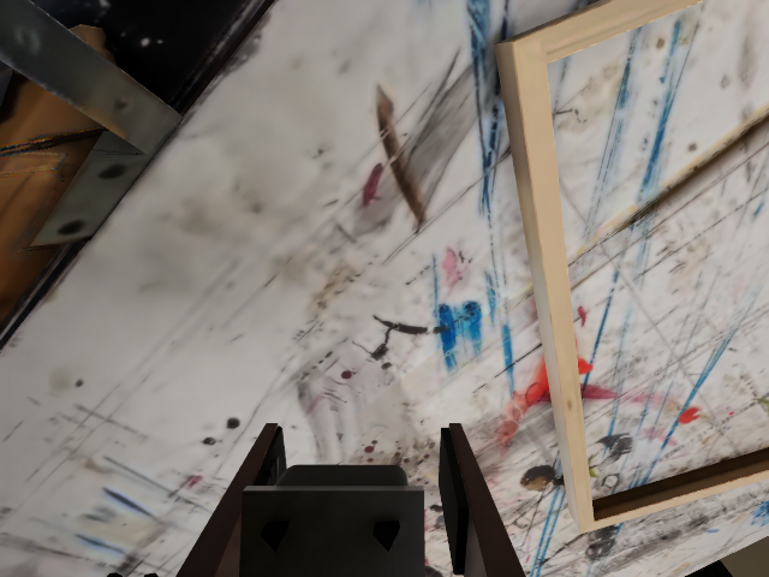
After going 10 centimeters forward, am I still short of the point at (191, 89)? Nope.
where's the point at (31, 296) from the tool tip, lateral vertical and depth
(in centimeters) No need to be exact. Left by 18 centimeters, up by 4 centimeters, forward by 7 centimeters.
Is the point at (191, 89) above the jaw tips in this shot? Yep.
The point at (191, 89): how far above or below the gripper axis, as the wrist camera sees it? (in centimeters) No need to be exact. Up by 13 centimeters.
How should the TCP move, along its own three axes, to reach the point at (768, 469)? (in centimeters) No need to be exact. Right by 29 centimeters, down by 11 centimeters, forward by 12 centimeters.
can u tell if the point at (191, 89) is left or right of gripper Left.
